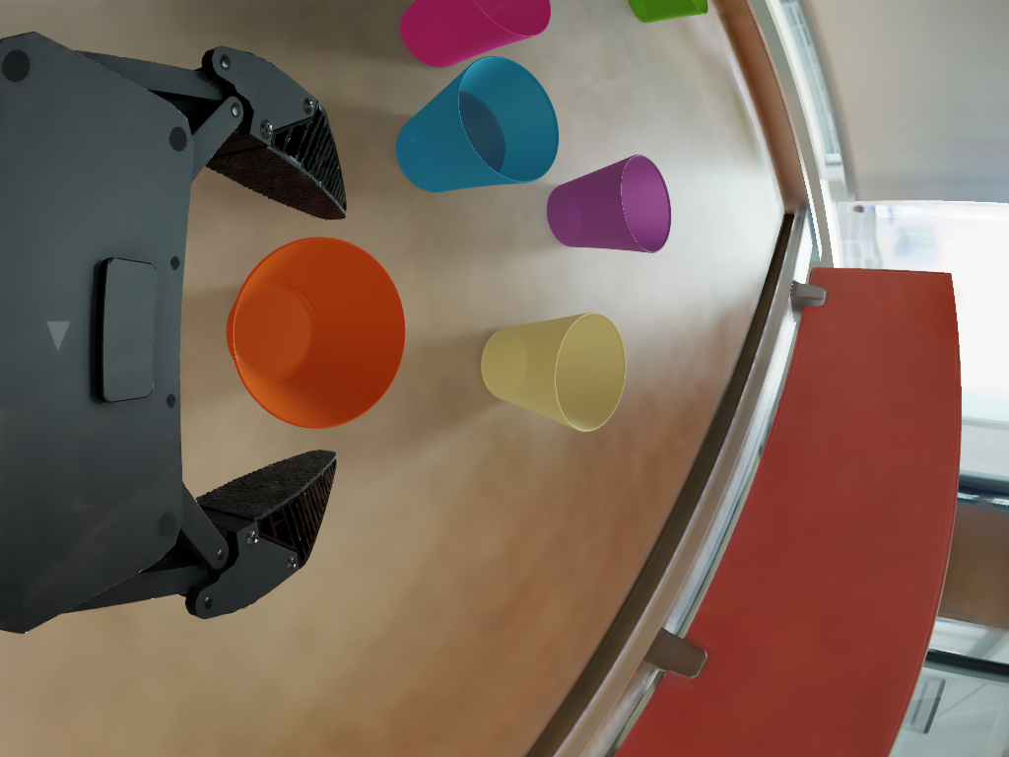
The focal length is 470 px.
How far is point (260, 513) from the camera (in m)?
0.117
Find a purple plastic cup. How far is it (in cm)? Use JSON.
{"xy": [640, 210], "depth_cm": 38.1}
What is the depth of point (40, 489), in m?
0.040
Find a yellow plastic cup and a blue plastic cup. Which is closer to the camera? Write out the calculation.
Yellow plastic cup: pixel (560, 370), depth ~ 36.8 cm
Blue plastic cup: pixel (447, 148), depth ~ 23.5 cm
Compare the depths: 23.5 < 36.8
Closer to the camera: blue plastic cup
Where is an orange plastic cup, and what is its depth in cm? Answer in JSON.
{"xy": [302, 349], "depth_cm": 25.6}
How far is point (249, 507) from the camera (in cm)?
12.0
